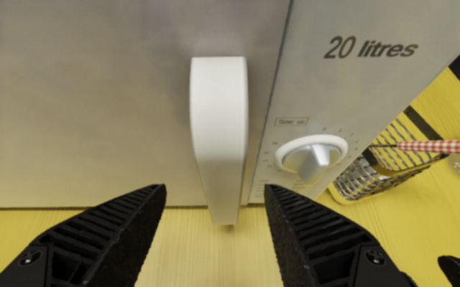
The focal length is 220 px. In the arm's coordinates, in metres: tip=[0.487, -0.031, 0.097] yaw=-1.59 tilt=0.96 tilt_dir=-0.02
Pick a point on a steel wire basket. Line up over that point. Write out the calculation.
Steel wire basket: at (359, 179)
Spot straight below the gripper: (221, 224)
Error right in the picture ≈ 0.168 m
Error up in the picture ≈ 0.064 m
Picture right, in the arm's axes = (cos(yaw), sin(yaw)) = (cos(-1.59), sin(-1.59)) = (-0.019, -1.000)
Picture up, in the arm's axes = (-sin(yaw), cos(yaw)) = (1.000, -0.019)
Move = error right · picture right + error up · picture up = 0.168 · (-0.019, -1.000) + 0.064 · (1.000, -0.019) = (0.061, -0.169) m
Target = tip + move = (0.487, -0.031) + (0.061, -0.169) = (0.548, -0.200) m
Length of the move = √(0.061² + (-0.169)²) = 0.180 m
Lined up to begin with (within 0.02 m)? 0.180 ≥ 0.02, so no
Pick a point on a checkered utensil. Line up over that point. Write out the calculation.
Checkered utensil: at (428, 145)
Spot straight below the gripper: (221, 224)
Error right in the picture ≈ 0.189 m
Error up in the picture ≈ 0.062 m
Picture right, in the arm's axes = (cos(yaw), sin(yaw)) = (cos(-1.59), sin(-1.59)) = (-0.019, -1.000)
Picture up, in the arm's axes = (-sin(yaw), cos(yaw)) = (1.000, -0.019)
Move = error right · picture right + error up · picture up = 0.189 · (-0.019, -1.000) + 0.062 · (1.000, -0.019) = (0.058, -0.190) m
Target = tip + move = (0.487, -0.031) + (0.058, -0.190) = (0.545, -0.221) m
Length of the move = √(0.058² + (-0.190)²) = 0.199 m
Lined up to begin with (within 0.02 m)? 0.199 ≥ 0.02, so no
